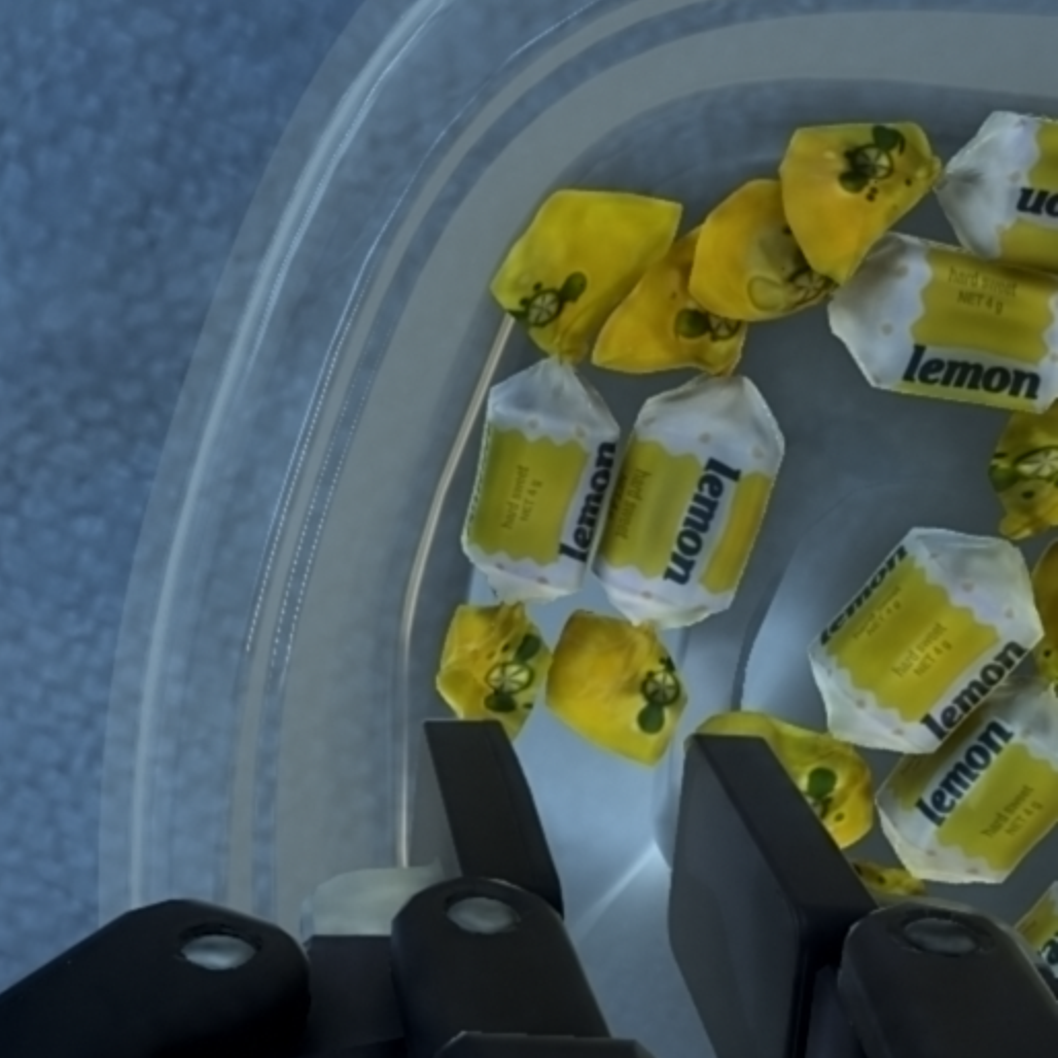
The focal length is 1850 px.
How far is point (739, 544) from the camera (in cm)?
19.1
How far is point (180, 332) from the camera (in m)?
0.207
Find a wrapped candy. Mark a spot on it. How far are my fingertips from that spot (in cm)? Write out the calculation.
Where the fingertips would meet: pixel (587, 824), depth ≈ 17.1 cm
Wrapped candy: pixel (554, 272), depth ≈ 19.4 cm
Ahead = object depth - fingertip depth = 19.4 - 17.1 = 2.3 cm
Right of the fingertips ≈ 0.0 cm
Down from the fingertips ≈ -5.4 cm
Distance = √(ahead² + right² + down²) = √(2.3² + 0.0² + (-5.4)²) = 5.9 cm
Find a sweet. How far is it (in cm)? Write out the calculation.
Location: (715, 449)
Edges: (637, 761), (702, 306)
Apparent span = √((702 - 637)² + (761 - 306)²) = 460 px
Actual span ≈ 5.0 cm
Depth = focal length · actual span / apparent span = 1850 · 5.0 / 460 = 20.1 cm
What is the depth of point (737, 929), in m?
0.150
